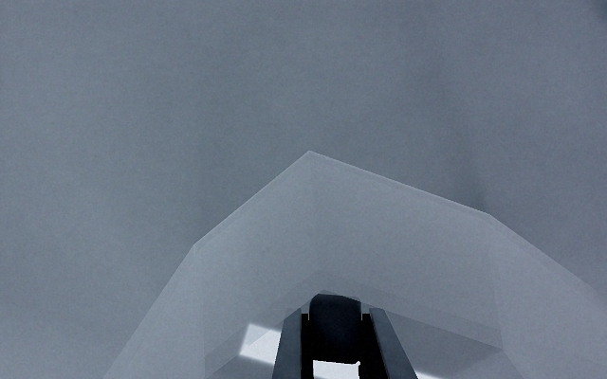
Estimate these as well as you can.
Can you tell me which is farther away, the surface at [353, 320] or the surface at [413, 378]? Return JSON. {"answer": "surface at [353, 320]"}
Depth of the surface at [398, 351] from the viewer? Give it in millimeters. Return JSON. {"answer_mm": 119}
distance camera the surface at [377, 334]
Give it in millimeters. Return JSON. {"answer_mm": 126}
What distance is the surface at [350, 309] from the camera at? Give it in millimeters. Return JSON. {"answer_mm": 134}
